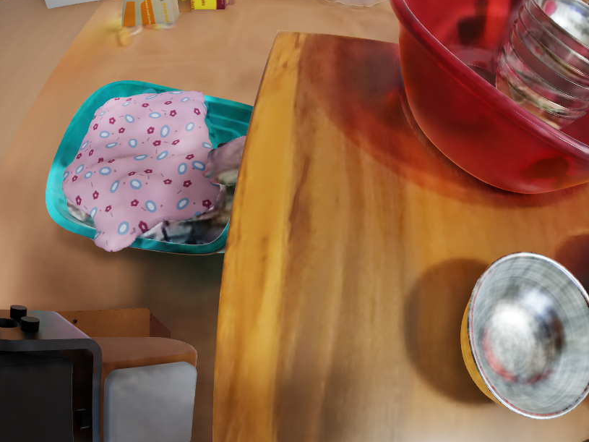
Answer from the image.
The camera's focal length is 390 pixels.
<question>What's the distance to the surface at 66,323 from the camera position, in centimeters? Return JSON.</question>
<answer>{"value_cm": 6.8}</answer>
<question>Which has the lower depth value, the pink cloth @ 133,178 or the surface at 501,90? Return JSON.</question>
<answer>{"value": "surface at 501,90"}</answer>
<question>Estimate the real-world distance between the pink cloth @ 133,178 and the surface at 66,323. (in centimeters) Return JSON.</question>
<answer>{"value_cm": 69.6}</answer>
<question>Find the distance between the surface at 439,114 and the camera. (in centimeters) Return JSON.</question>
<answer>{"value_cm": 29.9}</answer>
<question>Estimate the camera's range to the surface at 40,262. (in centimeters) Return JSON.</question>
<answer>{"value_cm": 104.7}</answer>
